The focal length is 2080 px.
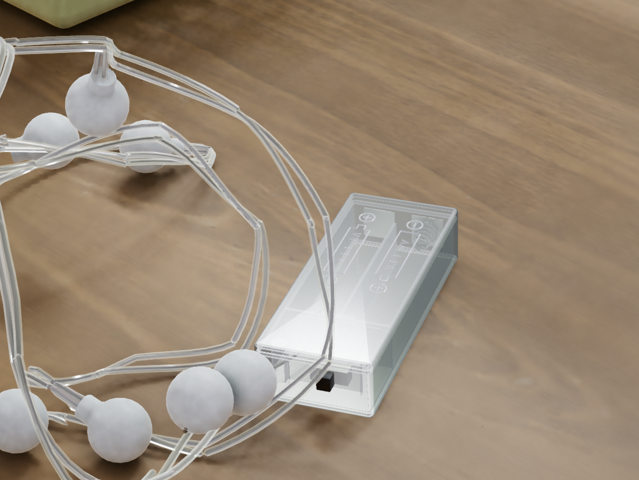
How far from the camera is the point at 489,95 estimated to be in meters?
0.659

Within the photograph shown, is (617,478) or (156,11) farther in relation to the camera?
(156,11)

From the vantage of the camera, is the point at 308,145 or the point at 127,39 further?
the point at 127,39

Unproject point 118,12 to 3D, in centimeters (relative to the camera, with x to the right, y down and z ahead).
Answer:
(-6.9, -7.8, 71.8)

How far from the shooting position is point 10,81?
678 mm

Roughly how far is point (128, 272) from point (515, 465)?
0.135m

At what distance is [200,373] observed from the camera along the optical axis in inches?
18.85

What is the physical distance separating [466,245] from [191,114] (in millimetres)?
115

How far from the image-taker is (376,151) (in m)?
0.632

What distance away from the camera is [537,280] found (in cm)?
57.0

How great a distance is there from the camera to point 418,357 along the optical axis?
54.1 cm

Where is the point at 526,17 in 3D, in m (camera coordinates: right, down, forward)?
(0.070, -0.075, 0.704)

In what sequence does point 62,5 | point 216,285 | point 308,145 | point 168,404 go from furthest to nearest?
point 62,5 > point 308,145 > point 216,285 > point 168,404

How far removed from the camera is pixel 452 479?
1.637ft

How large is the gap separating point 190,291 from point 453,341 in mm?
76

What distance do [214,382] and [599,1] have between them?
0.943 ft

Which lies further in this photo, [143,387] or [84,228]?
[84,228]

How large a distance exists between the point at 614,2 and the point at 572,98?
0.071m

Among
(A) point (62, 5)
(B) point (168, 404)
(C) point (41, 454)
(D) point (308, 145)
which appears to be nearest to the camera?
(B) point (168, 404)

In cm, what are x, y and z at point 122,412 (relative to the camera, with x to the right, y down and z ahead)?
(-4.7, 4.2, 50.0)

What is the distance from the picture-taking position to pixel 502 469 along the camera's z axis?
0.501 m

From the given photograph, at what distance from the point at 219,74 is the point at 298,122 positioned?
0.042 m

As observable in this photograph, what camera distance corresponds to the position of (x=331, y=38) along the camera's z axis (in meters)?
0.696
